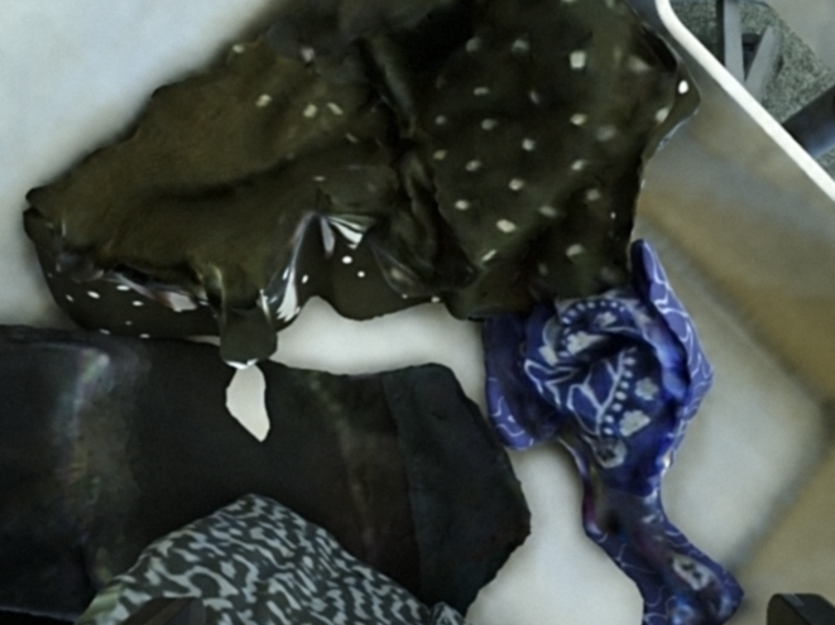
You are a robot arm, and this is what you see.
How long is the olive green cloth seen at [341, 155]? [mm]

about 182mm

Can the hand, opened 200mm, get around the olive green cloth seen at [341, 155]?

yes

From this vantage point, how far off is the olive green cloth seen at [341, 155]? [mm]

about 241mm

